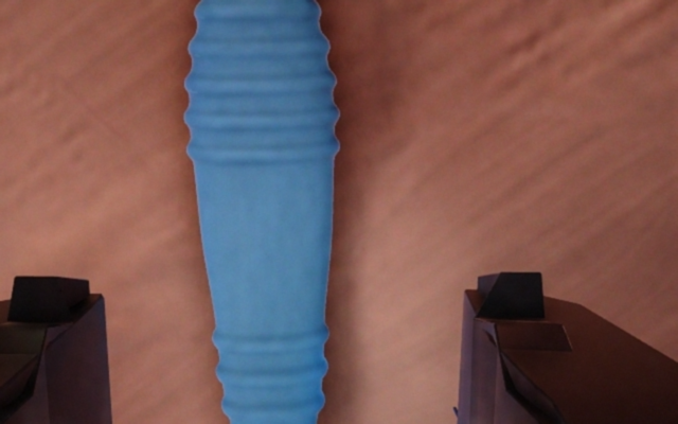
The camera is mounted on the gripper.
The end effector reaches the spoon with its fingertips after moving 0.6 centimeters left, 1.5 centimeters up and 4.0 centimeters forward.
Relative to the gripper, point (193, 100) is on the left.
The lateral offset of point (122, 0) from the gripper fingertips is 2.9 centimeters left.
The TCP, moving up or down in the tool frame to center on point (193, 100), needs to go 3.0 centimeters up.
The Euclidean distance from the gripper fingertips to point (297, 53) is 5.0 centimeters.
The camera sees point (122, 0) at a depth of 13.1 centimeters.
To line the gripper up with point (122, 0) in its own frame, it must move 4.5 centimeters up.
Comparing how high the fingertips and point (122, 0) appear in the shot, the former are lower.
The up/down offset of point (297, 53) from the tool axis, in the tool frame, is 3.7 centimeters up.
